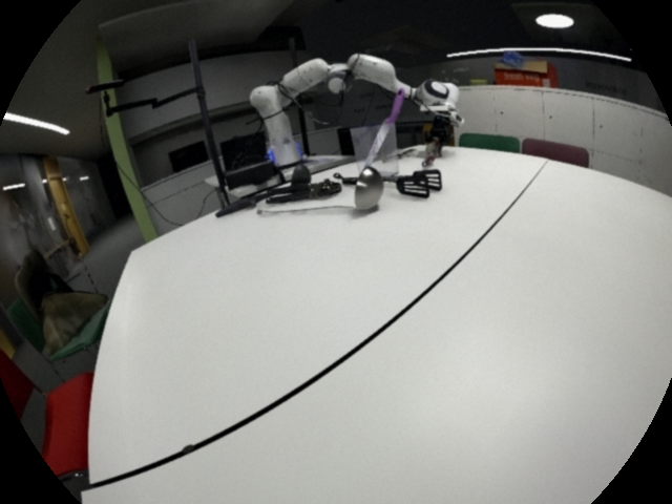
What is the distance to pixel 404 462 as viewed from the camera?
0.373 ft

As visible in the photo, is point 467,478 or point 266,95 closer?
point 467,478

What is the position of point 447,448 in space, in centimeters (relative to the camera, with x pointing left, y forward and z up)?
(-7.3, 11.4, -12.9)

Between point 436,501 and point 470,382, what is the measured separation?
0.095m

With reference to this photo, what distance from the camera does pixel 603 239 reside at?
0.241m

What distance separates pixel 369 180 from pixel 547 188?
489mm

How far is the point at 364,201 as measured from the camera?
467 millimetres

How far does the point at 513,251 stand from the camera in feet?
0.924

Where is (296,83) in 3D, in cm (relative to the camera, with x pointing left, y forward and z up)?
(16.3, 85.0, 69.8)

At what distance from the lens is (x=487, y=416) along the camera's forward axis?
124mm

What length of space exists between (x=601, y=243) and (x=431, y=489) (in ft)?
1.428

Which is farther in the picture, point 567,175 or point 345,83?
point 345,83

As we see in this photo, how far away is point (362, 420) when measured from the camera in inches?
5.83

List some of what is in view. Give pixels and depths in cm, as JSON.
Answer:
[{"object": "green chair", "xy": [90, 333], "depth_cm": 65.6}, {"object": "draped coat", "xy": [81, 305], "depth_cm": 74.8}]

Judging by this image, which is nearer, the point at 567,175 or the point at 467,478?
the point at 467,478

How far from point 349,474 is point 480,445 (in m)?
0.088

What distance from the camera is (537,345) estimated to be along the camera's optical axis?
0.515ft

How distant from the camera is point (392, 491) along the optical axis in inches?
3.82
